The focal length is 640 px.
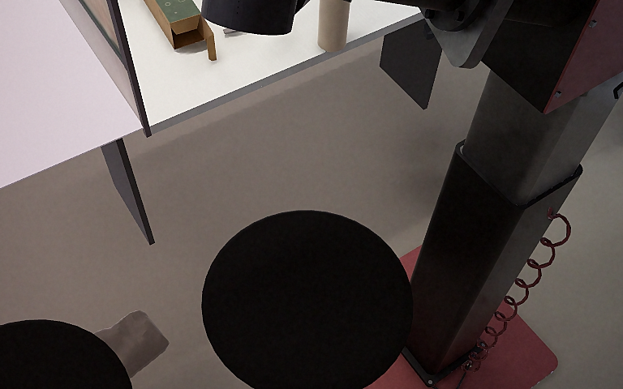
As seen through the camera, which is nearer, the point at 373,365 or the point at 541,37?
the point at 541,37

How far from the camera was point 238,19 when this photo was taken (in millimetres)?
544

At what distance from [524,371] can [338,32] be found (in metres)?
0.984

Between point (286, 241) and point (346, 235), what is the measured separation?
0.128 m

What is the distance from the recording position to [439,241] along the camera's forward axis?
1.234 meters

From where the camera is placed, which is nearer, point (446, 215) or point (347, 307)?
point (446, 215)

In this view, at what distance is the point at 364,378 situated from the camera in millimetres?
1189

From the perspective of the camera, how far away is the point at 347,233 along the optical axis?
1.358 meters

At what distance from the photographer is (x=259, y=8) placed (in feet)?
1.775

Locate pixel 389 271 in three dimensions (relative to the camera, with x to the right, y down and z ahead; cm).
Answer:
(16.1, 15.9, 130.8)

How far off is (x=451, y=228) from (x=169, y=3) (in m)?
0.677

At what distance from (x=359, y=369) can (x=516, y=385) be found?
23.57 inches

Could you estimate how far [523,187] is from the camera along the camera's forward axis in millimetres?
965

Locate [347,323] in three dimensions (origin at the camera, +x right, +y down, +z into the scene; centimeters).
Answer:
(7.0, 25.1, 123.4)

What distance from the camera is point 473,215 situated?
109.4cm

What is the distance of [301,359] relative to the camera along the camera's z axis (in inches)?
46.87

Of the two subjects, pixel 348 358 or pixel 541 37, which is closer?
pixel 541 37
